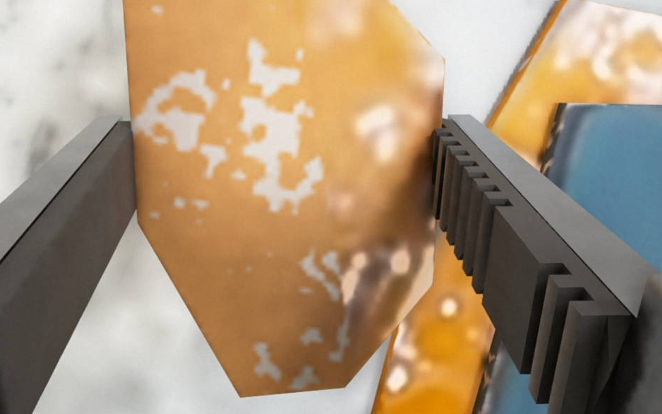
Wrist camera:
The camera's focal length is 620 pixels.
Input: Which is farther out, the spot at pixel (198, 209) or the spot at pixel (612, 172)?
Options: the spot at pixel (612, 172) | the spot at pixel (198, 209)
Output: the spot at pixel (612, 172)
Input: depth from camera for the spot at pixel (96, 185)
Options: 0.043 m | 0.070 m | 0.114 m
Output: 0.070 m
Input: What is the distance between the camera and the spot at pixel (459, 400)?
Options: 0.278 m | 0.391 m | 0.140 m | 0.198 m
Output: 0.140 m
